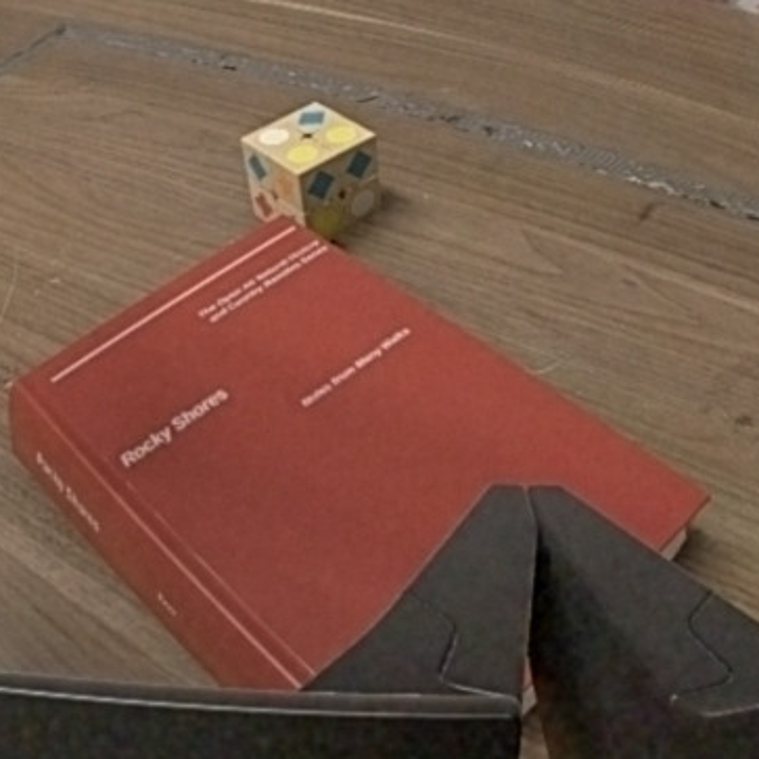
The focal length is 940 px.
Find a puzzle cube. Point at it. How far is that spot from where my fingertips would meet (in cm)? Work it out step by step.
Where the fingertips would meet: at (518, 526), depth ≈ 11.2 cm
Puzzle cube: at (335, 191), depth ≈ 45.9 cm
Forward = object depth - fingertip depth = 45.9 - 11.2 = 34.7 cm
Right of the fingertips ≈ -5.5 cm
Down from the fingertips ≈ -12.5 cm
Straight-line distance = √(forward² + right² + down²) = √(34.7² + (-5.5)² + (-12.5)²) = 37.3 cm
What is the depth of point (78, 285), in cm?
46.5
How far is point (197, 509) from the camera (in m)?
0.324
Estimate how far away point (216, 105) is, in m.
0.577
